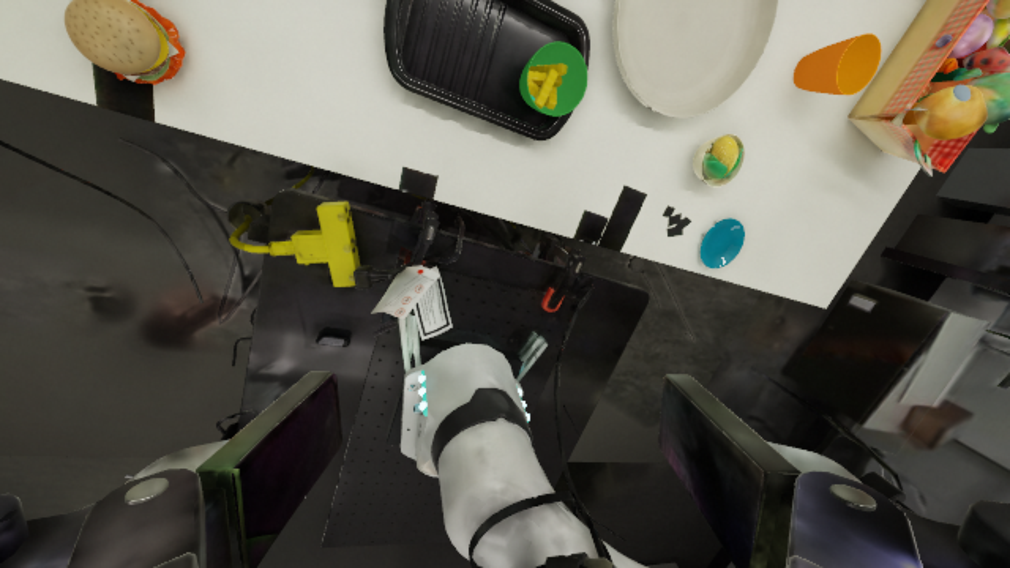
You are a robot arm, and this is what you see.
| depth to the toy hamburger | 35 centimetres |
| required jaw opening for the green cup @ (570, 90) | 8 centimetres |
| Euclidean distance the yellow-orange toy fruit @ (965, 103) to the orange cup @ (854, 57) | 16 centimetres |
